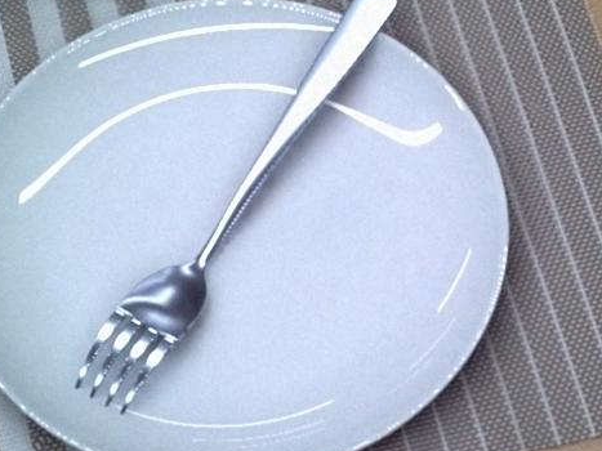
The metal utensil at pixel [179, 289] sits 36.7 in from the camera.
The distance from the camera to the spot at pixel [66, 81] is 38.5 in.
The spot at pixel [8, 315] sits 36.7 in from the camera.
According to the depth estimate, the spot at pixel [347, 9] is 38.6 in from the camera.
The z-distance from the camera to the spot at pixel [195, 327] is 36.7 in.
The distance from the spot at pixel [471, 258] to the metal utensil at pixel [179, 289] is 4.1 in.
